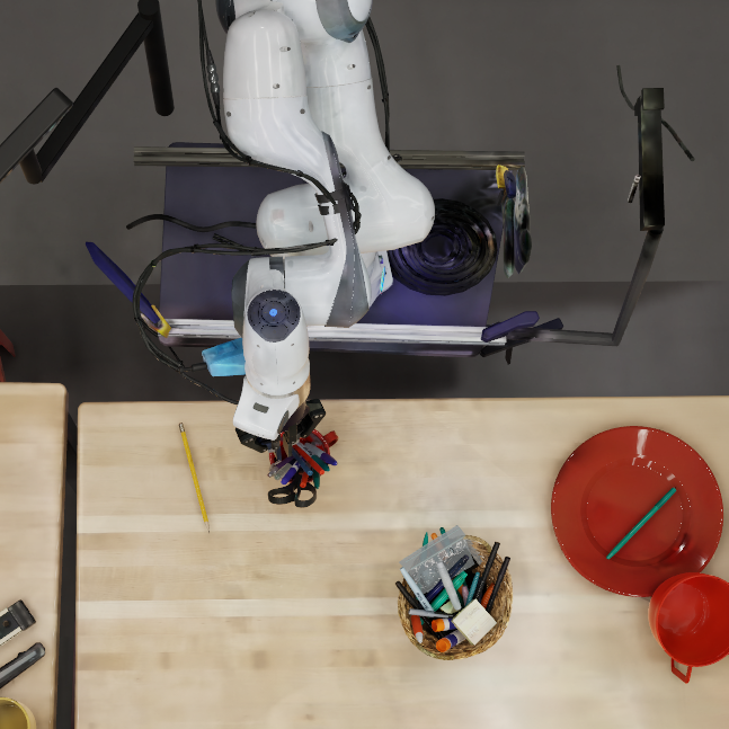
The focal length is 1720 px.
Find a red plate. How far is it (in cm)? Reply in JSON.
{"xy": [598, 496], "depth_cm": 264.9}
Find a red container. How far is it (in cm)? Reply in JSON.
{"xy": [695, 599], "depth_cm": 260.6}
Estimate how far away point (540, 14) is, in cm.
381.3
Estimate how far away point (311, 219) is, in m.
2.408
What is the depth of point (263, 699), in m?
2.586
